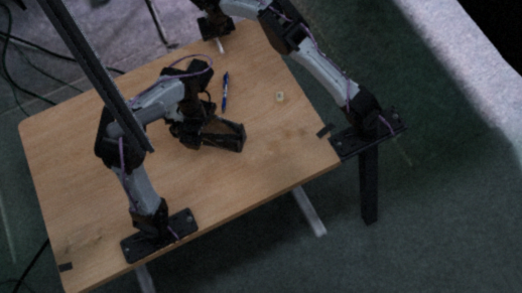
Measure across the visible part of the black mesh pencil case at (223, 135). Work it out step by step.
True span ≈ 8.0 cm
Endpoints: (219, 148), (228, 120)
Span in the image = √((228 - 219)² + (148 - 120)²) = 29 px
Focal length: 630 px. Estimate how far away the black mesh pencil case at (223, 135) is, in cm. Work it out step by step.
Depth = focal length · true span / span in the image = 630 · 8.0 / 29 = 173.8 cm
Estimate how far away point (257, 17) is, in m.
1.55
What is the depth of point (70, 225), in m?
1.68
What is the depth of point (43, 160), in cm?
180.7
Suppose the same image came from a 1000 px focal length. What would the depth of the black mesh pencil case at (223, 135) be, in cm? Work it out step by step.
Depth = focal length · true span / span in the image = 1000 · 8.0 / 29 = 275.9 cm
